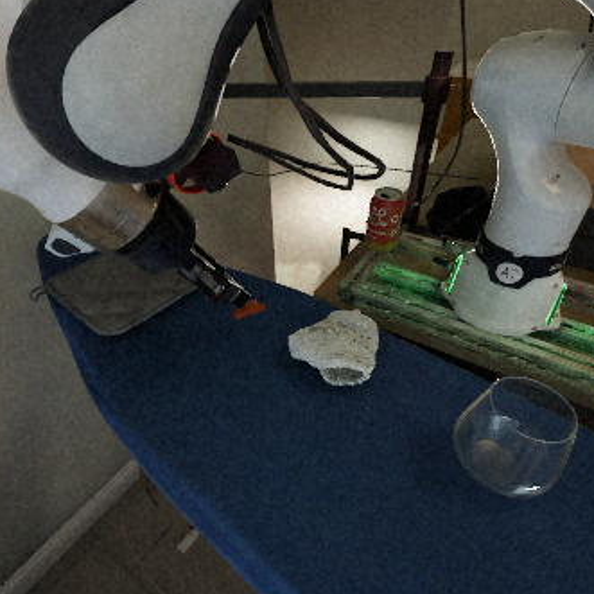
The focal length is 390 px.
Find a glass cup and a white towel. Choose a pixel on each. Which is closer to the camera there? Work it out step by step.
Glass cup: pixel (532, 415), depth ≈ 39.9 cm
White towel: pixel (329, 340), depth ≈ 48.2 cm
Depths: 39.9 < 48.2
Answer: glass cup
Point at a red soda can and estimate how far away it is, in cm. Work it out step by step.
Pixel: (390, 200)
Edge pixels: (379, 252), (389, 186)
Apparent span = √((389 - 379)² + (252 - 186)²) = 67 px
Real span ≈ 12.8 cm
Distance from the camera = focal length · real span / apparent span = 390 · 12.8 / 67 = 74.5 cm
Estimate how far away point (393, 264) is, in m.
0.777
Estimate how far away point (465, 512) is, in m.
0.376
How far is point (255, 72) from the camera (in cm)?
109.6
